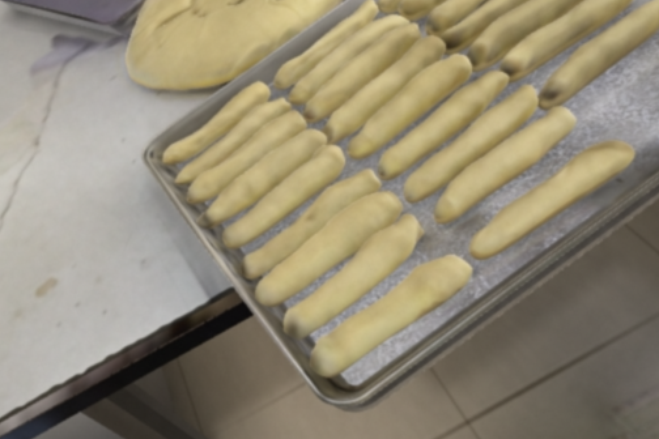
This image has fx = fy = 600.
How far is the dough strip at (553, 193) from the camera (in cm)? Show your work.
Physical size ≈ 14.6 cm
Opposite edges: (469, 250), (628, 144)
Apparent size = √((628 - 469)² + (250 - 144)²) = 191 px
Depth = focal length · physical size / apparent size = 600 · 14.6 / 191 = 45.9 cm
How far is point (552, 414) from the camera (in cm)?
132.0
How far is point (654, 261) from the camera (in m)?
1.425
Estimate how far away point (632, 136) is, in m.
0.501
